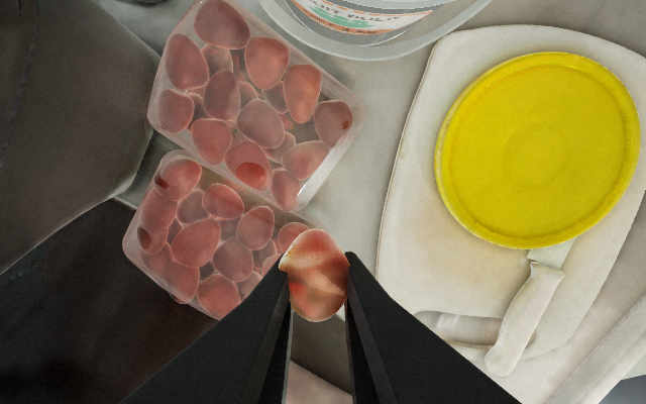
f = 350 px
The actual distance between pixel column 450, row 343 and the white handled knife seen at column 533, row 289 is close to 10 cm.
From the camera's viewpoint, the farther of the white handled knife seen at column 533, row 289 and the strawberry pack seen at column 276, row 102 is the white handled knife.
The clear plastic tub seen at column 348, row 40 lies at roughly 26 cm from the camera.
The picture puts the yellow lid seen at column 547, row 171 at a depth of 30 cm.
Pixel column 60, row 185 is at a depth of 19 cm.
distance from the strawberry pack seen at column 276, row 102 to the clear plastic tub seen at column 348, row 40 is roughly 8 cm
Between pixel column 334, row 287 and pixel column 450, row 343, the object deeper in the scene is pixel column 450, row 343.
Taking depth into account, the yellow lid seen at column 547, row 171 and pixel column 334, row 287 are 28 cm apart.
